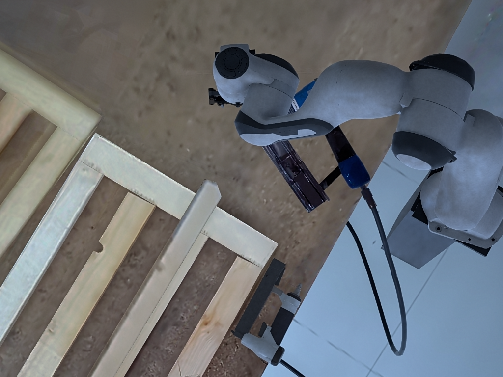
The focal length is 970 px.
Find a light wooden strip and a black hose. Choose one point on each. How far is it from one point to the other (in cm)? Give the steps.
Light wooden strip: pixel (121, 342), depth ~ 231.3 cm
Black hose: pixel (385, 248), depth ~ 241.8 cm
Difference across the image ~ 68.2 cm
Depth difference = 241.8 - 231.3 = 10.5 cm
Distance = sqrt(difference across the image**2 + depth difference**2) = sqrt(68.2**2 + 10.5**2) = 69.0 cm
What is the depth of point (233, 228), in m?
2.363
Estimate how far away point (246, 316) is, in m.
2.319
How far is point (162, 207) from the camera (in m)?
2.380
